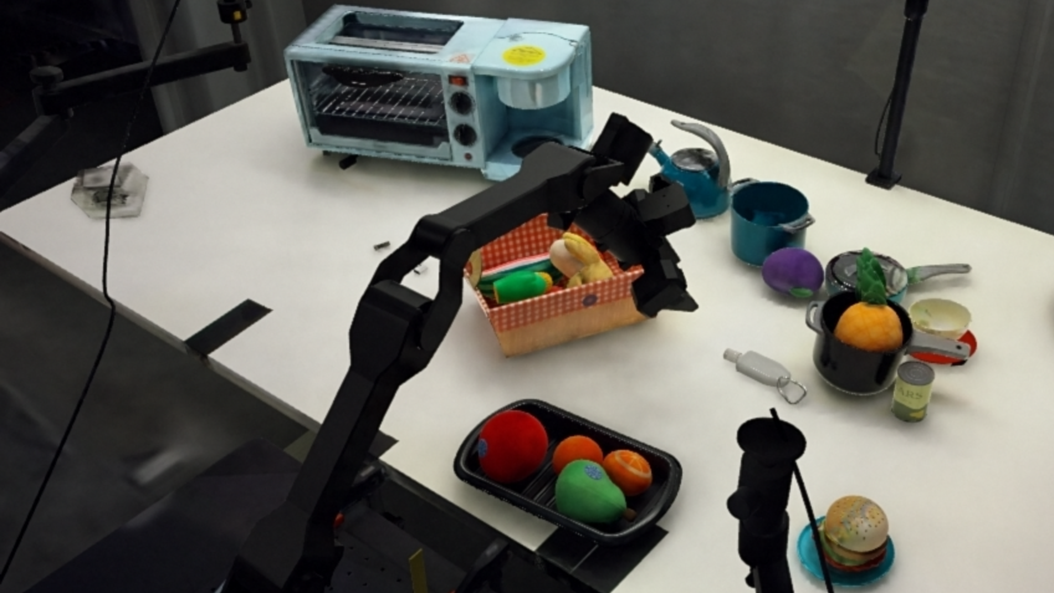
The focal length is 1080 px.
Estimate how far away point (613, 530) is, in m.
1.17
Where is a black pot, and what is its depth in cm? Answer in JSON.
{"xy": [829, 359], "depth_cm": 131.4}
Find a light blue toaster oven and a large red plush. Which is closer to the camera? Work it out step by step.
Light blue toaster oven: pixel (504, 87), depth ~ 164.1 cm
Large red plush: pixel (508, 453), depth ~ 117.6 cm
Comparison: 117.6 < 164.1
Closer to the camera: large red plush
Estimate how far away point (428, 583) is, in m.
1.18
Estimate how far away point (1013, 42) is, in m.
2.00
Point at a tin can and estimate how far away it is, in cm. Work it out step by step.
Location: (921, 383)
Opposite edges: (907, 422), (918, 361)
Size in pixels = sqrt((918 - 907)**2 + (422 - 361)**2) = 62 px
Physical size ~ 7.5 cm
Depth = focal length * physical size / size in pixels = 1080 * 7.5 / 62 = 130.6 cm
